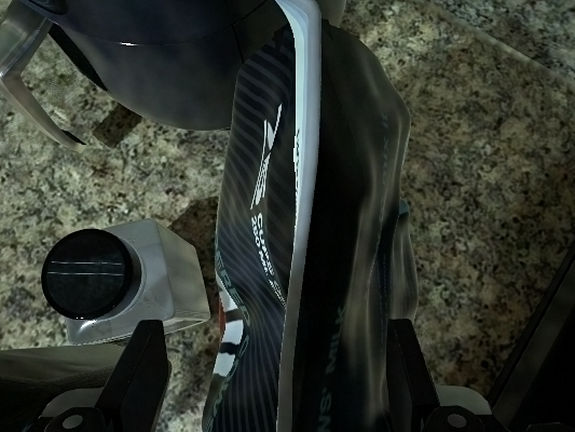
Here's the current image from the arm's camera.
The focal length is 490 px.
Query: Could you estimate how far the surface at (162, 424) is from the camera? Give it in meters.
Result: 0.43m
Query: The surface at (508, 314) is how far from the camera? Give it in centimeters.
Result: 44cm
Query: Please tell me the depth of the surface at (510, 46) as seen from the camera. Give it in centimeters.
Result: 50cm
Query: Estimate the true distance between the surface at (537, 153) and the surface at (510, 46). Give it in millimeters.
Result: 117mm
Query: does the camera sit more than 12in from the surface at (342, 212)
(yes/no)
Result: No
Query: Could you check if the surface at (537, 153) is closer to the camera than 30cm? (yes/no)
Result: No
